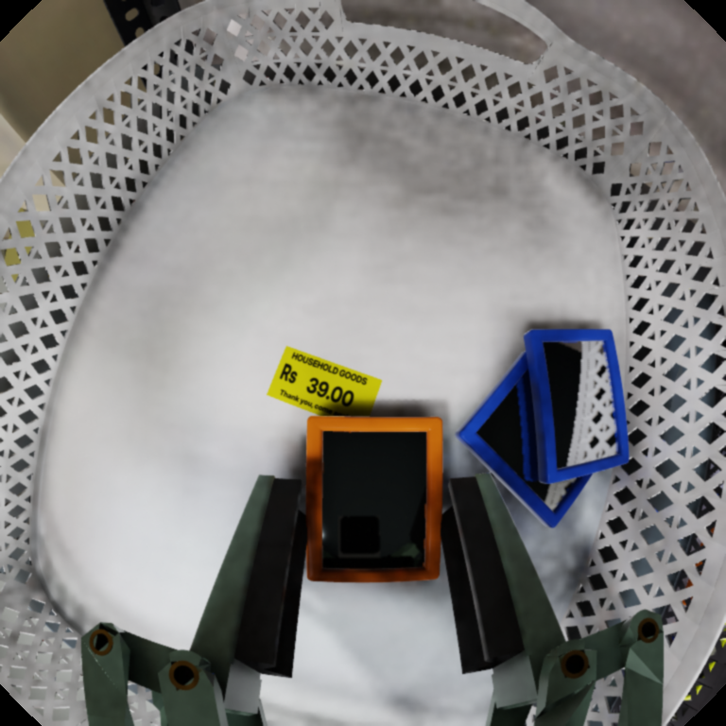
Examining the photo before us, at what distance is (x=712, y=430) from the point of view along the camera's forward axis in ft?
0.368

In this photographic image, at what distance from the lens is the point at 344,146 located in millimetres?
135

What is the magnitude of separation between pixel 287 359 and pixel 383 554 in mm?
71

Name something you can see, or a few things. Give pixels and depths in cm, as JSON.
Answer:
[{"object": "small orange mirror", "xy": [385, 534], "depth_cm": 9.2}, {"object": "small blue mirror", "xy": [594, 429], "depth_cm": 9.8}, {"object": "white basket", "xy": [220, 249], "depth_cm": 12.1}]

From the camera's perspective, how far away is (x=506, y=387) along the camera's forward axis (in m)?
0.105

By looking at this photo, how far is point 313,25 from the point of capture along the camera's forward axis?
107mm

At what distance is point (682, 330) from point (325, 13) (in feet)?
0.887

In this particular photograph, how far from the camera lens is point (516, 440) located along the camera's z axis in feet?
0.338

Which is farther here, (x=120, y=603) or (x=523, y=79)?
(x=523, y=79)

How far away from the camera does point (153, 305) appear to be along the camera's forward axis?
11.5 centimetres

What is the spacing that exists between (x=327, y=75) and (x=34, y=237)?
186 millimetres

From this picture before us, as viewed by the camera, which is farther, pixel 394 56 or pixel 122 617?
pixel 394 56

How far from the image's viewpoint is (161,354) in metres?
0.111

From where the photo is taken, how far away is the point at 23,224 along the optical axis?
858mm

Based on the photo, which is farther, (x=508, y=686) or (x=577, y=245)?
(x=577, y=245)

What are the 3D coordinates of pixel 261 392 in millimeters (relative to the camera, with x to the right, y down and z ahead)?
(-34, 10, 109)

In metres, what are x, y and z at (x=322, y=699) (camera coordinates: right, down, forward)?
(-0.016, 0.131, 0.082)
